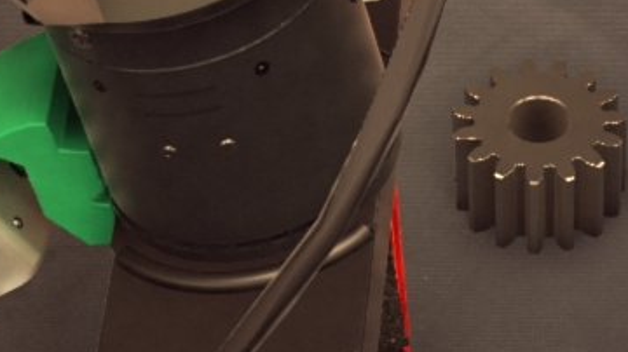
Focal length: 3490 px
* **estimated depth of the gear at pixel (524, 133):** 85 centimeters
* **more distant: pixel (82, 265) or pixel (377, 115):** pixel (82, 265)
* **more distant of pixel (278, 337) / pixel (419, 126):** pixel (419, 126)
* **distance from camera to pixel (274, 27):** 61 centimeters
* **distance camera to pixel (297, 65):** 62 centimeters
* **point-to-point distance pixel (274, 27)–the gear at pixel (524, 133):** 25 centimeters
